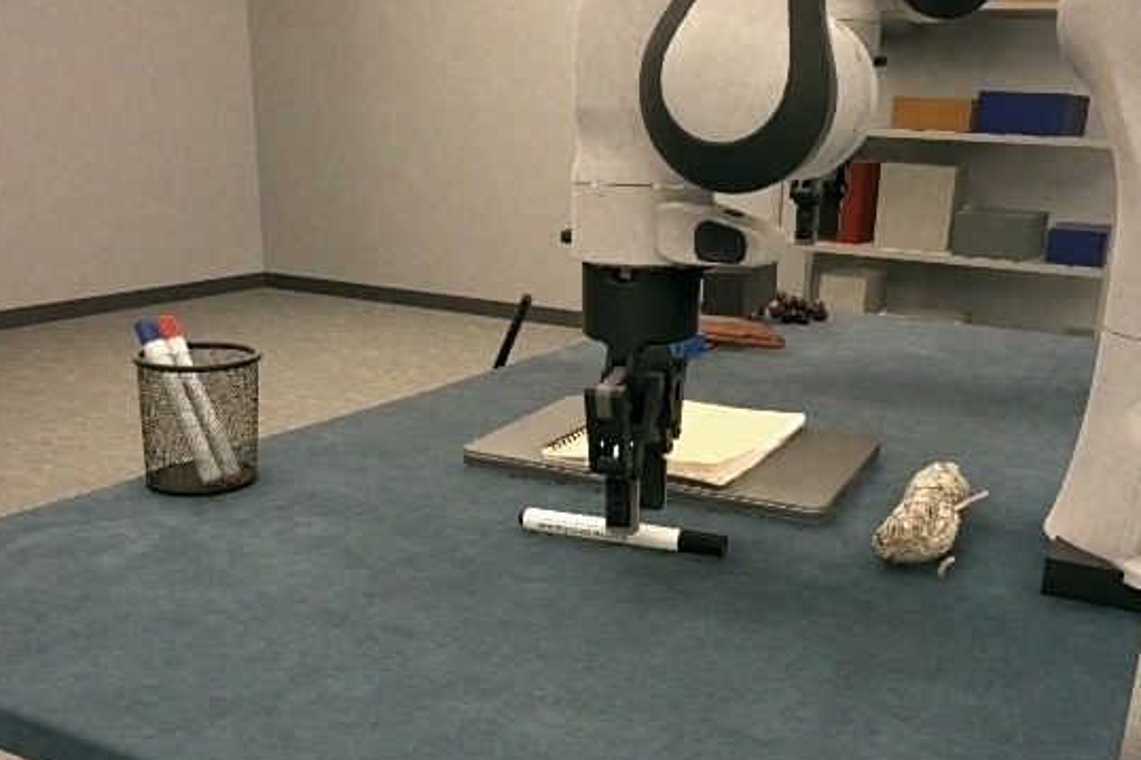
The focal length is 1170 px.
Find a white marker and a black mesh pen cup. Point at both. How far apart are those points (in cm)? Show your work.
White marker: pixel (549, 521), depth ~ 80.5 cm
Black mesh pen cup: pixel (159, 481), depth ~ 87.4 cm
Difference in the image plane ~ 29.8 cm
Depth difference = 87.4 - 80.5 = 6.9 cm
Total distance = sqrt(difference in the image plane**2 + depth difference**2) = sqrt(29.8**2 + 6.9**2) = 30.6 cm
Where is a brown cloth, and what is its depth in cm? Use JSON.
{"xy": [731, 331], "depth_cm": 146.3}
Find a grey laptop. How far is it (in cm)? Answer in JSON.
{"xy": [816, 483], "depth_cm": 89.3}
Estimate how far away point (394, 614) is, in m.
0.676
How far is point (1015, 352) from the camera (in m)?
1.509
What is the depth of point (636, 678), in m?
0.613
